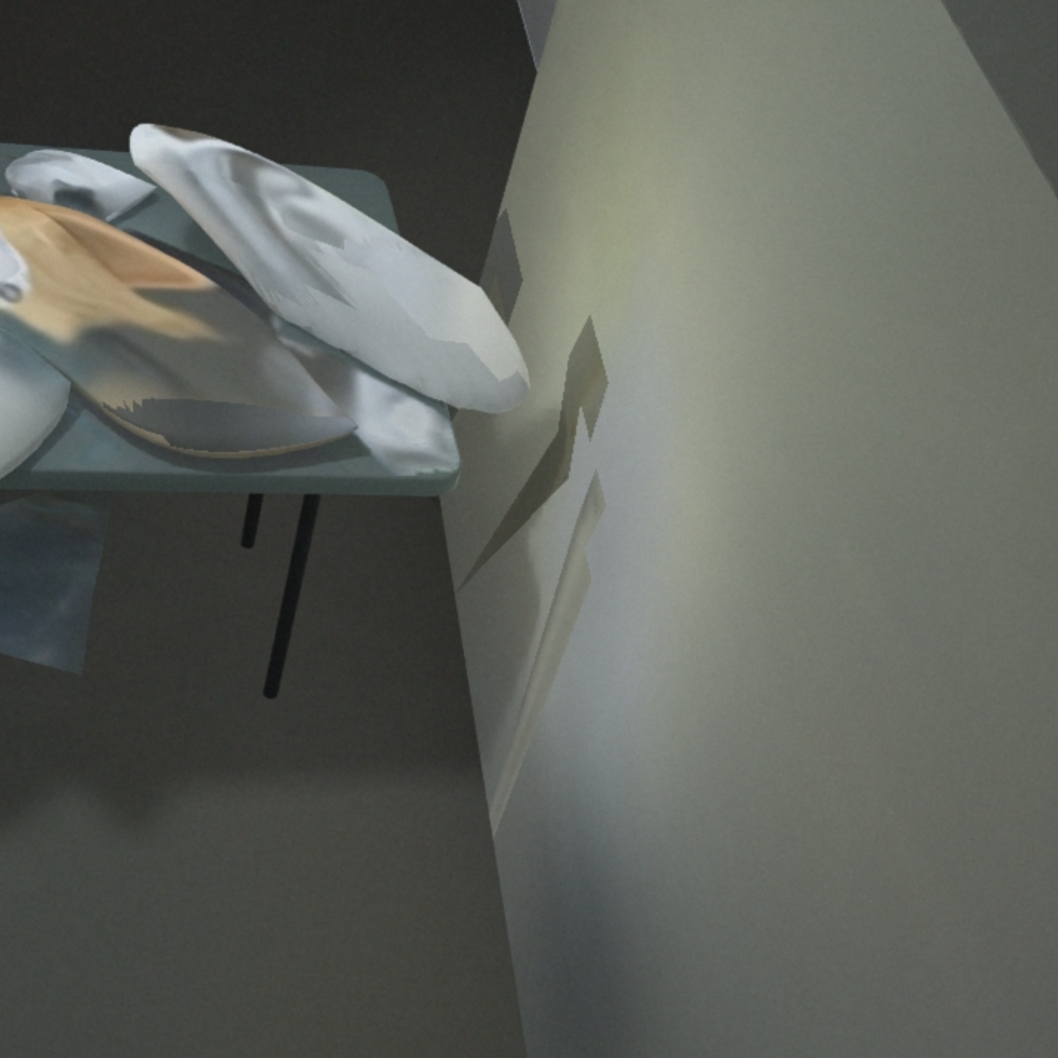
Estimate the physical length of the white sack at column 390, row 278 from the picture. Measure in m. 0.65 m.
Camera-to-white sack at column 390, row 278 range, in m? Around 2.42 m.
